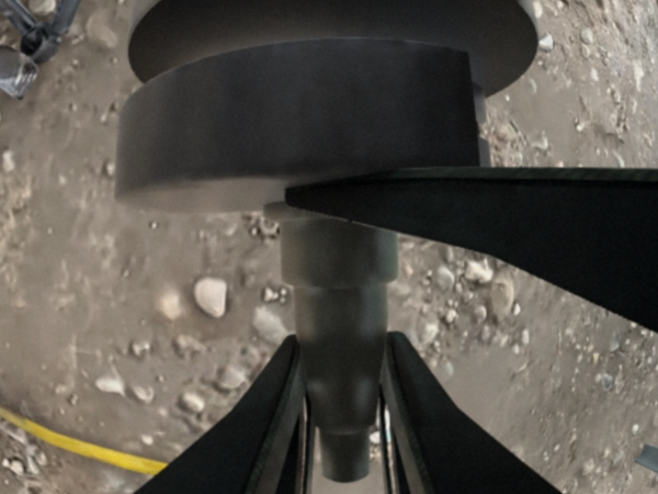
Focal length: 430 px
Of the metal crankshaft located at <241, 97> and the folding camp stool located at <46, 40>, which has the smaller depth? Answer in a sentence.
The metal crankshaft located at <241, 97> and the folding camp stool located at <46, 40> differ in depth, and the closer of them is the metal crankshaft.
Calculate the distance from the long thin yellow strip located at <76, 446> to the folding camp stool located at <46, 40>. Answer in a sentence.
The long thin yellow strip located at <76, 446> and the folding camp stool located at <46, 40> sit about 29.4 cm from each other.
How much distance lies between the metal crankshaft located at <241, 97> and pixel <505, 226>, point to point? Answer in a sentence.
The real-world distance between the metal crankshaft located at <241, 97> and pixel <505, 226> is approximately 3.4 cm.
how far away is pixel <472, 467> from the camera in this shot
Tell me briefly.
The z-distance from the camera to pixel <472, 467> is 5.0 cm.
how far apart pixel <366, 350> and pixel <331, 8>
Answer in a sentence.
The segment joining pixel <366, 350> and pixel <331, 8> has a length of 6.8 cm.
